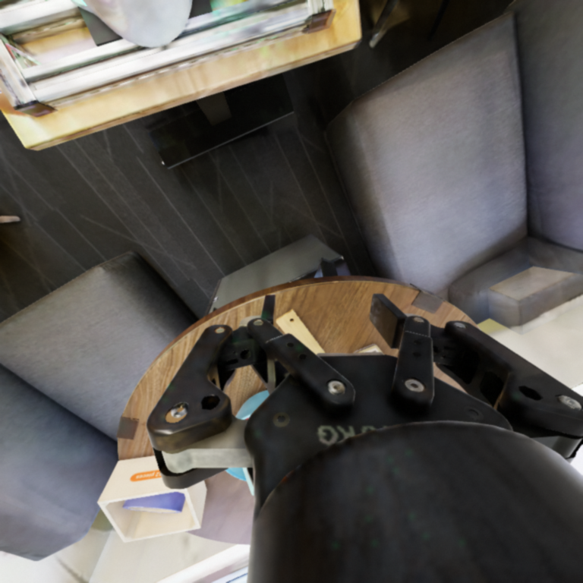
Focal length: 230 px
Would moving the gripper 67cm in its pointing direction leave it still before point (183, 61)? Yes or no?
No.
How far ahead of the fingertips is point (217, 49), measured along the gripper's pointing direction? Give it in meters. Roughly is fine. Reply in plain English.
Depth-wise, along the approach, point (217, 49) lies in front of the fingers by 0.31m.
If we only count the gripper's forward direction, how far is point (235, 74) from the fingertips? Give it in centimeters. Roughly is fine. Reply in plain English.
The fingertips would come level with point (235, 74) after a forward move of 35cm.
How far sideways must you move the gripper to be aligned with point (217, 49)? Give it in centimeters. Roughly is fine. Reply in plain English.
The side-to-side move that centers the gripper on point (217, 49) is 12cm left.
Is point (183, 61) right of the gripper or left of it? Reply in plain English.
Horizontally, point (183, 61) is offset from the gripper to the left.
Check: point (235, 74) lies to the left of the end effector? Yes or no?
Yes.
